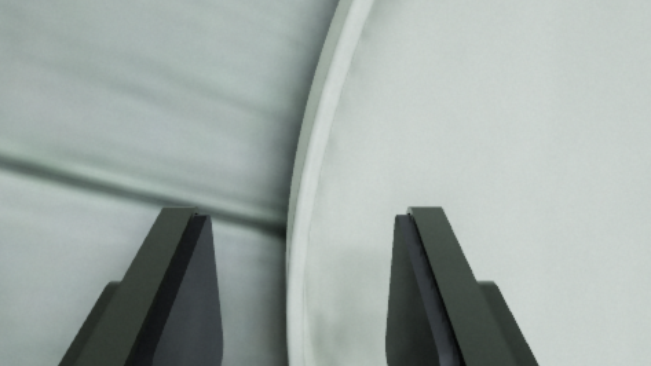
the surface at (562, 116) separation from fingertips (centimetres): 7
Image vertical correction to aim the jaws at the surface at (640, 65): up
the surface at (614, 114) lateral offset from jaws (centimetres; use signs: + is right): 7
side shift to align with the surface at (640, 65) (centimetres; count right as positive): 8
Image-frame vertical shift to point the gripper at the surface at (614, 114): up
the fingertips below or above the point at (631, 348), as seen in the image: above
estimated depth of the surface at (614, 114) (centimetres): 13
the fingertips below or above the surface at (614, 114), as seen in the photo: below
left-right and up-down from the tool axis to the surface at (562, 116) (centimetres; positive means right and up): 6, 2
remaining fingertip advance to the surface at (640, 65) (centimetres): 5
